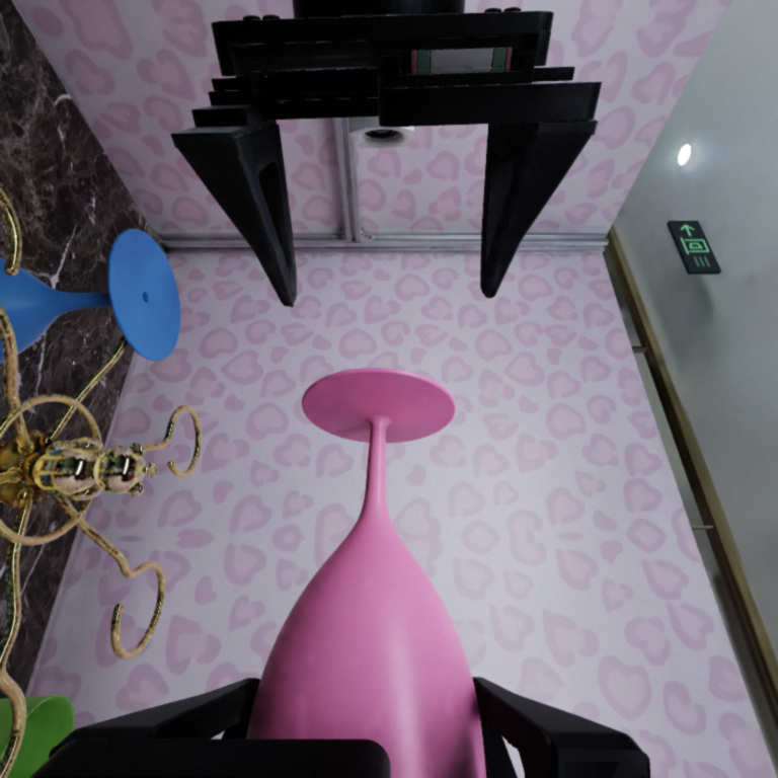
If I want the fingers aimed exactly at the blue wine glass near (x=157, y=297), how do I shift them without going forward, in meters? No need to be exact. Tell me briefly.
Approximately 0.13 m left and 0.18 m up.
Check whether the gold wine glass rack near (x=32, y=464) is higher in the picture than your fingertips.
Yes.
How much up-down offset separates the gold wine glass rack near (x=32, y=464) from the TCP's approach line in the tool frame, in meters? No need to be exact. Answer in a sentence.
Jog 0.08 m up.
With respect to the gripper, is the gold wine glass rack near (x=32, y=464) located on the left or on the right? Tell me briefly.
Looks like left.
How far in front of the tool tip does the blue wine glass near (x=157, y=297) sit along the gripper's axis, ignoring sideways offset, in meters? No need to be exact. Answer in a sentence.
The blue wine glass near (x=157, y=297) is 0.08 m ahead.
